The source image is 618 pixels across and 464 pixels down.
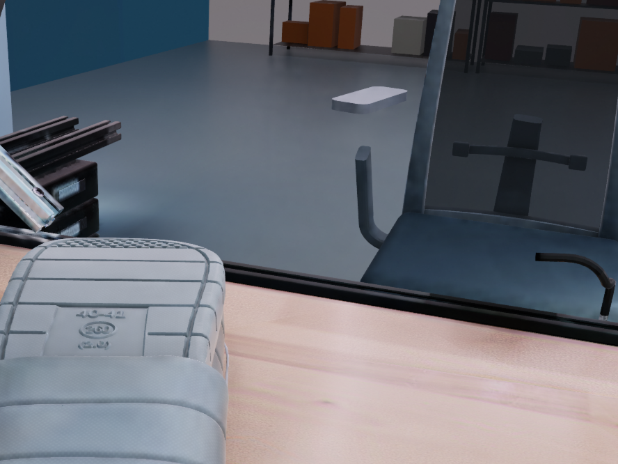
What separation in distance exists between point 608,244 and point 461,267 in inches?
15.15

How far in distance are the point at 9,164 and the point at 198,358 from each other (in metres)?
0.329

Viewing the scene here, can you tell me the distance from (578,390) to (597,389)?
0.42 inches

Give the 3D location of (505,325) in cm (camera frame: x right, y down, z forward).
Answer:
(12.3, 5.8, 51.7)

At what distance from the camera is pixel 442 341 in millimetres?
482

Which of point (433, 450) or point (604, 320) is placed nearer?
point (433, 450)

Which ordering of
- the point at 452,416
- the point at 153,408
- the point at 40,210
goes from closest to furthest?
the point at 153,408
the point at 452,416
the point at 40,210

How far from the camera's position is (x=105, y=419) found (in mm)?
276

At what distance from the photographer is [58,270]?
394 mm

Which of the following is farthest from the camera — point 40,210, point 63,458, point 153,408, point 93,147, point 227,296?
point 93,147

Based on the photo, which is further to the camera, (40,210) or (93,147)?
(93,147)

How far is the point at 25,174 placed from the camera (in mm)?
589

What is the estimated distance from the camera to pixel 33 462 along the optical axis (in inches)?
10.22

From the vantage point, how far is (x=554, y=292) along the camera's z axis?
58.65 inches

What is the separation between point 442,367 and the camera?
452 mm

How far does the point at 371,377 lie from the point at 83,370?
7.26 inches

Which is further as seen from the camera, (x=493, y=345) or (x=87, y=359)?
(x=493, y=345)

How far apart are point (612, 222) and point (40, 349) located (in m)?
1.631

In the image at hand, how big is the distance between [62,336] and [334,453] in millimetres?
131

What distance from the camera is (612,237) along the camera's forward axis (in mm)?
1796

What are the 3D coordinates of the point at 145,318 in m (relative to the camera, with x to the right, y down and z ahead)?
(-0.072, 0.038, 0.356)

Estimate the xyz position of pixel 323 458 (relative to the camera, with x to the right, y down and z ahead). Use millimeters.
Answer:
(6, 101, 366)

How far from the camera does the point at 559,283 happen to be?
5.024 ft
